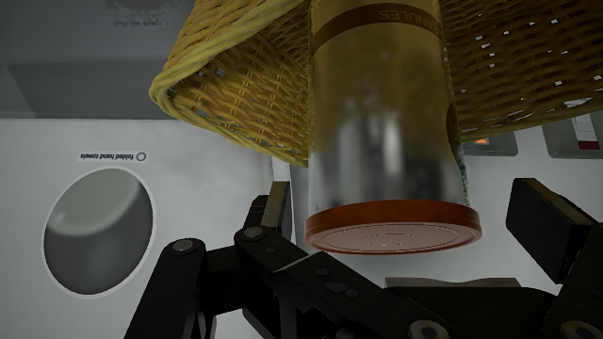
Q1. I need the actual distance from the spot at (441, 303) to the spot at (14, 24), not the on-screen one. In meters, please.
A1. Roughly 0.288 m

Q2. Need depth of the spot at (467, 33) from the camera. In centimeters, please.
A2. Roughly 23.7 cm

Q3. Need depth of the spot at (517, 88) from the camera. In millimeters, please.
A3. Roughly 223 mm

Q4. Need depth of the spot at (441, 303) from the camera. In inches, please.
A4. Roughly 3.2 in

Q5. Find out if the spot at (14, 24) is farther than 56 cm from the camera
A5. No

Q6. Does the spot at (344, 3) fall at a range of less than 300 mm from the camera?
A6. Yes

